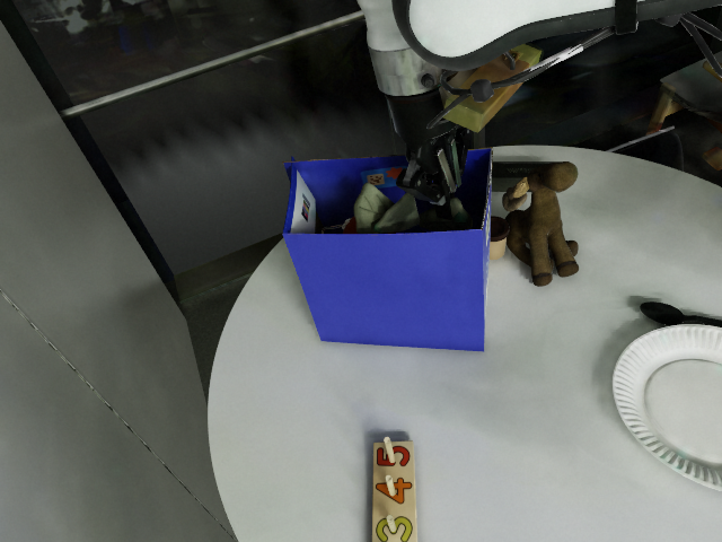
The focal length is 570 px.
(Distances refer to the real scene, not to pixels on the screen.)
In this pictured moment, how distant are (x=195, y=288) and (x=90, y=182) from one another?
0.85 m

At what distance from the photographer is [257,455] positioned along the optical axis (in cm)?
74.1

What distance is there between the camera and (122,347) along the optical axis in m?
1.37

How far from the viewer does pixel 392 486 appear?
0.65 metres

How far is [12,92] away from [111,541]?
104.9 cm

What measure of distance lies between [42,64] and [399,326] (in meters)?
1.68

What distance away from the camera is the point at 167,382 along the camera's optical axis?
166.0cm

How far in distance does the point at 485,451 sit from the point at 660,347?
27.2 centimetres

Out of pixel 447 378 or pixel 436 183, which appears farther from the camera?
pixel 447 378

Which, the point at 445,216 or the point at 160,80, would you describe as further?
the point at 160,80

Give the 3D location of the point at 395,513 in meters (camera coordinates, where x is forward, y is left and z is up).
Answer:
(0.650, -0.039, -0.276)

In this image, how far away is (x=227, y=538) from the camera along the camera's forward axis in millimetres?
1606

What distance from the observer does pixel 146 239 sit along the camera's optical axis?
2398mm

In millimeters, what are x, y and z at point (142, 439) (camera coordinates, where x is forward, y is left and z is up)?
(1242, 476, -368)

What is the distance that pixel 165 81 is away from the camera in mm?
1929

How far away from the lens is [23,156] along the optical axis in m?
1.23

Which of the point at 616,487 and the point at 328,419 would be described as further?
the point at 328,419
